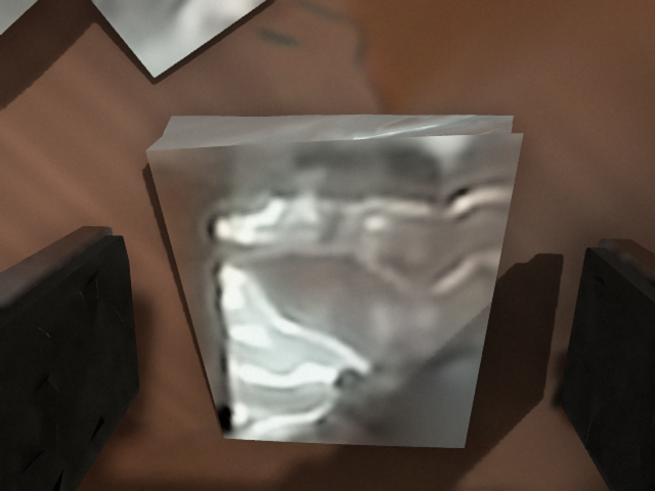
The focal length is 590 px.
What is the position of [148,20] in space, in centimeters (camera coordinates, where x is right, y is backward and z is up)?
(-2.3, -7.7, 2.9)

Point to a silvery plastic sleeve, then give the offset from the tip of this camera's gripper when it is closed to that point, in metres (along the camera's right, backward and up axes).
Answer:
(372, 285), offset (0.004, -0.005, 0.005)

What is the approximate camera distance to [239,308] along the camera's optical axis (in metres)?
0.09

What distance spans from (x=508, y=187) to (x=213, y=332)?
48mm

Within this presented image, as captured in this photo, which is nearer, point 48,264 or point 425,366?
point 48,264

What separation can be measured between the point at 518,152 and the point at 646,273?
0.02 meters

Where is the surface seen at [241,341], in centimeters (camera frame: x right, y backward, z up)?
(-1.3, -9.0, -1.5)

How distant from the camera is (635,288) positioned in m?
0.06

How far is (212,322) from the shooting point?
0.290ft

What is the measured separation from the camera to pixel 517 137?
0.08 metres

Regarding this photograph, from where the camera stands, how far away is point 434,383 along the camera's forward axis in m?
0.09

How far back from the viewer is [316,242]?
83 mm

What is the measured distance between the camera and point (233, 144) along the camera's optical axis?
0.08 m

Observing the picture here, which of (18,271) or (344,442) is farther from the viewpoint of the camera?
(344,442)

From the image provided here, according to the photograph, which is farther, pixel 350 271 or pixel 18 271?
pixel 350 271

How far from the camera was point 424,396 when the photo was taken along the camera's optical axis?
3.65 inches
